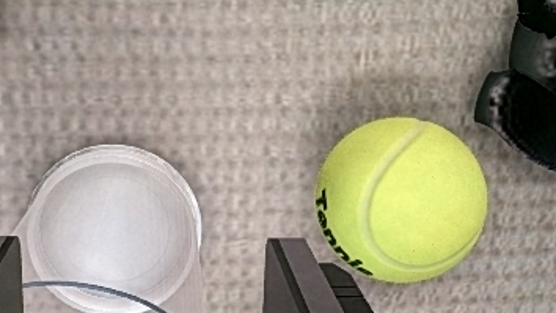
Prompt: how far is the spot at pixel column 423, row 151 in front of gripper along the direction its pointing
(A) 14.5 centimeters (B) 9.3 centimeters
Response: A

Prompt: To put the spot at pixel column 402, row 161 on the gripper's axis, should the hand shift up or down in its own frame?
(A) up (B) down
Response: B

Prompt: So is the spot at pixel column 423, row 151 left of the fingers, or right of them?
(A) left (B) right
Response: B

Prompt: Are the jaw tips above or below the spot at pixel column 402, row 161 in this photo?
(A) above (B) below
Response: B

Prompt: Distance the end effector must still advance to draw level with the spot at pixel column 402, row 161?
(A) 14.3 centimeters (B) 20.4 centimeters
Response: A

